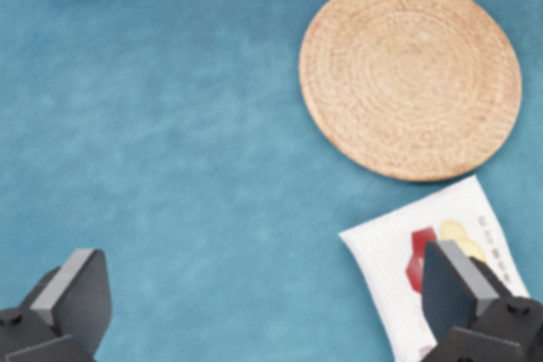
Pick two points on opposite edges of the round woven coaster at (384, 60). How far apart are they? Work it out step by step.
Actual span ≈ 15.5 cm
Opposite edges: (308, 27), (511, 129)
Span in the image = √((511 − 308)² + (129 − 27)²) = 227 px
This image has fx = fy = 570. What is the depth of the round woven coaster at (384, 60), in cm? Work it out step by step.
Depth = focal length × actual span / span in the image = 570 × 15.5 / 227 = 38.9 cm
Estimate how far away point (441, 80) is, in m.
0.365
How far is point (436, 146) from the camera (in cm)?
34.9
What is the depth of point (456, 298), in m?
0.118
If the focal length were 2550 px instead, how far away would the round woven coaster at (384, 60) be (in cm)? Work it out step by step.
Depth = focal length × actual span / span in the image = 2550 × 15.5 / 227 = 174.1 cm
